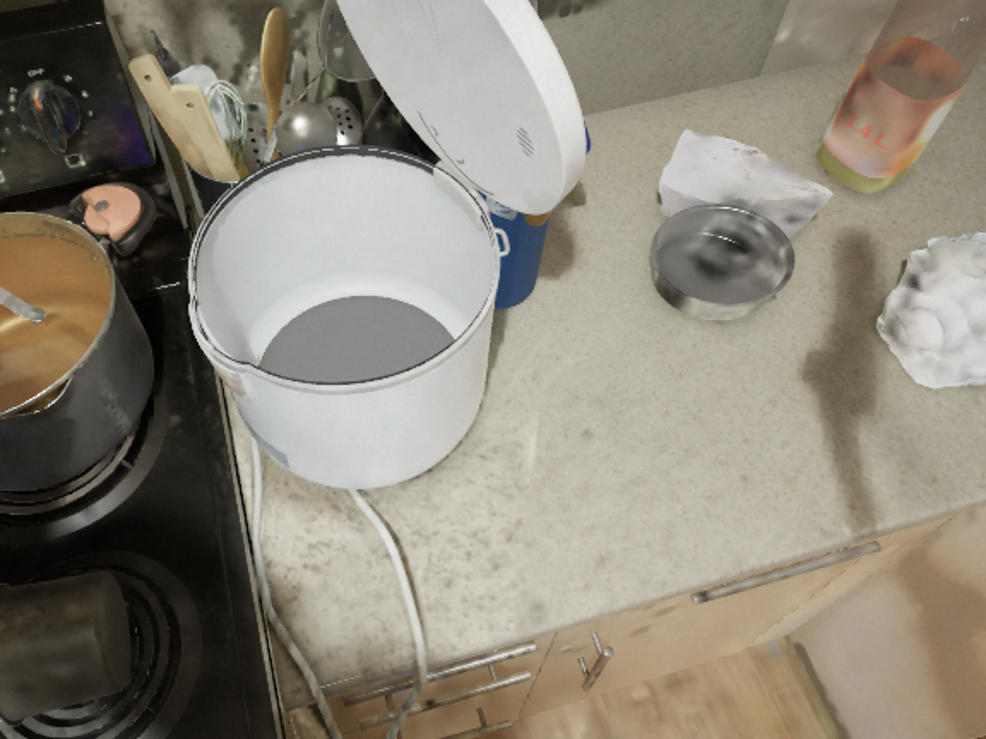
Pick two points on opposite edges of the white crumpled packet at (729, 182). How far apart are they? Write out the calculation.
Physical size ≈ 17.4 cm
Edge pixels: (664, 170), (826, 202)
Apparent size = √((826 - 664)² + (202 - 170)²) = 165 px
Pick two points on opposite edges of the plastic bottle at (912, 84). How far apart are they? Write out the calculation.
Physical size ≈ 10.6 cm
Edge pixels: (865, 56), (950, 107)
Apparent size = √((950 - 865)² + (107 - 56)²) = 99 px
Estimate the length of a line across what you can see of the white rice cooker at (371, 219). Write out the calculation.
Physical size ≈ 24.4 cm
Edge pixels: (256, 169), (499, 275)
Apparent size = √((499 - 256)² + (275 - 169)²) = 265 px
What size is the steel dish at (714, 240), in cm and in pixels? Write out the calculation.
Physical size ≈ 14.7 cm
Edge pixels: (652, 261), (795, 261)
Apparent size = 795 - 652 = 143 px
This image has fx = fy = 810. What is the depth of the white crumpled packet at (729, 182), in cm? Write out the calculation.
Depth = focal length · physical size / apparent size = 810 · 17.4 / 165 = 85.4 cm
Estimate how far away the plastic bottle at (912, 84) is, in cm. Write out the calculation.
Depth = focal length · physical size / apparent size = 810 · 10.6 / 99 = 86.7 cm
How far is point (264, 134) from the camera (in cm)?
87.2
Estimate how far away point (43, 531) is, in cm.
73.6
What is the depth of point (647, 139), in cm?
103.9
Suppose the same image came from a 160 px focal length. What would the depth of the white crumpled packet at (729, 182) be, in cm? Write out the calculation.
Depth = focal length · physical size / apparent size = 160 · 17.4 / 165 = 16.9 cm
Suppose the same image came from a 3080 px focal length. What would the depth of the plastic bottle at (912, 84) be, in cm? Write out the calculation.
Depth = focal length · physical size / apparent size = 3080 · 10.6 / 99 = 329.8 cm
